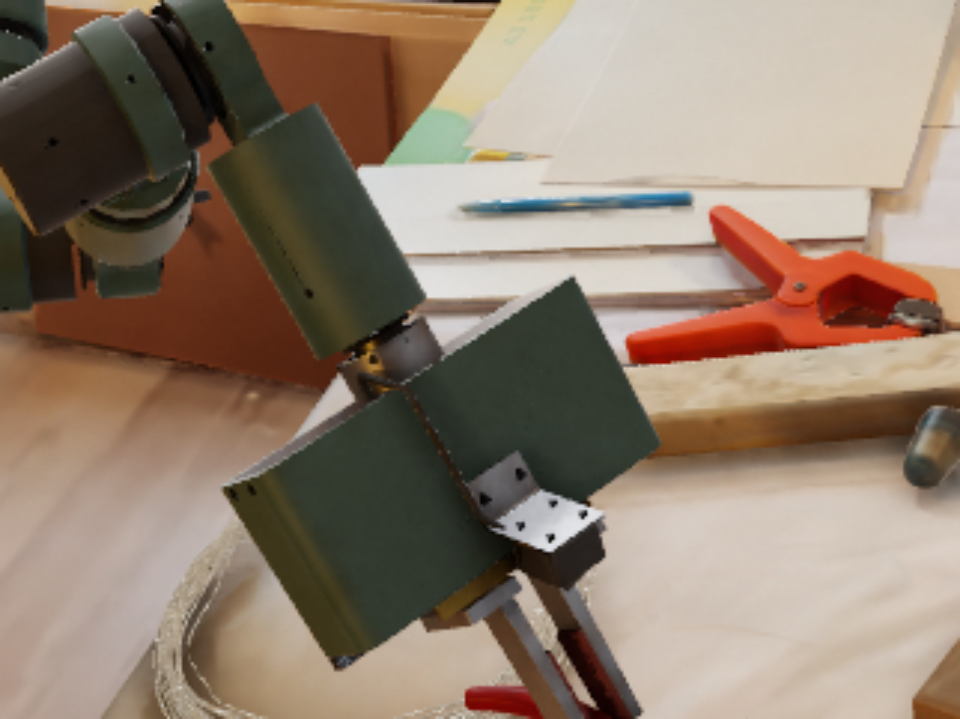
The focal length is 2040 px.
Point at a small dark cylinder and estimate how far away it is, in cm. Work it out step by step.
Pixel: (925, 460)
Opposite edges: (918, 488), (958, 408)
Size in pixels = sqrt((958 - 918)^2 + (488 - 408)^2) = 89 px
Physical size: about 4.3 cm
Depth = focal length * physical size / size in pixels = 2040 * 4.3 / 89 = 98.6 cm
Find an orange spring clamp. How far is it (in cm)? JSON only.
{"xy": [845, 278], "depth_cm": 104.7}
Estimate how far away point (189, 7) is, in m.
0.713
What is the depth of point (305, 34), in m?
2.537
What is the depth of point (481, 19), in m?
2.421
